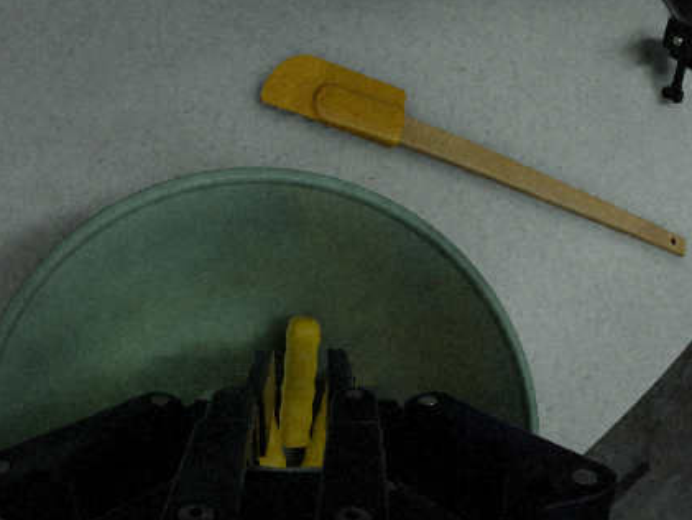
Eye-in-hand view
How far do I shift left or right to line up with the yellow utensil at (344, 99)? Answer in centimetres.
1.7 cm right
Along the tool's pointing axis, how far past the tip is the yellow utensil?
A) 2.8 cm
B) 8.5 cm
C) 14.8 cm
D) 4.8 cm
B)
How much more forward travel do the fingers need to be level with the surface at (314, 249)? Answer in centimetres.
1.0 cm
Self-check: in my camera frame, up or down to aim at the yellow utensil?
A) up
B) down
A)
sideways and vertical correction to aim the gripper at the surface at (653, 125)?
A) 24.7 cm left, 10.7 cm down
B) 24.7 cm left, 10.7 cm up
C) 24.7 cm right, 10.7 cm up
D) 24.7 cm right, 10.7 cm down
C)
In the wrist camera image, what side-to-side and up-down translation aligns the tool tip with the surface at (314, 249)?
A) 0.4 cm right, 4.4 cm up
B) 0.4 cm right, 4.4 cm down
A)
10 cm forward along the gripper axis — would that still leave it short of the surface at (653, 125)?
A) Yes
B) No
A)
